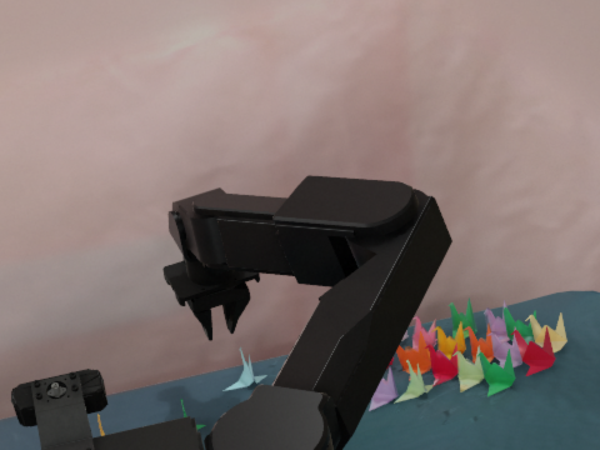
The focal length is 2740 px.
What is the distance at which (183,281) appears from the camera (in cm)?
325.5

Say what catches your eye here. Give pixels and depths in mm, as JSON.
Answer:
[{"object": "pale green crane", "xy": [471, 371], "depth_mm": 3270}, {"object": "pale blue crane", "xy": [248, 371], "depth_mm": 3372}, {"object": "red crane", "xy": [448, 366], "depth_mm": 3290}]

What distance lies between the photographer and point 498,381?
10.648 ft

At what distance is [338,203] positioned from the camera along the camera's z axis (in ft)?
9.843

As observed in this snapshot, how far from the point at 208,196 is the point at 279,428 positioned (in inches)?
20.05

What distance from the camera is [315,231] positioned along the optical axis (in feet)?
9.819

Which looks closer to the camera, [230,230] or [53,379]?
[53,379]

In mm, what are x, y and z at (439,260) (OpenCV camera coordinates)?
(152, 39, 2985)

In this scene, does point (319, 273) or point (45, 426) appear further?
point (319, 273)

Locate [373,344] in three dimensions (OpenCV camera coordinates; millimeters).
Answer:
(76, 124, 2843)

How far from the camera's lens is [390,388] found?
3.261 meters

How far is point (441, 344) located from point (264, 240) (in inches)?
14.15

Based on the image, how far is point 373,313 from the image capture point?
112.08 inches

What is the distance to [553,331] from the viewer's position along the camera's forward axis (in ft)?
10.814

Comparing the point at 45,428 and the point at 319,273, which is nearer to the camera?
the point at 45,428

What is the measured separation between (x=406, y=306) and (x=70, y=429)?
394mm

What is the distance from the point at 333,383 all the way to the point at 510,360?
490mm

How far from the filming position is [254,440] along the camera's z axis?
270.7cm
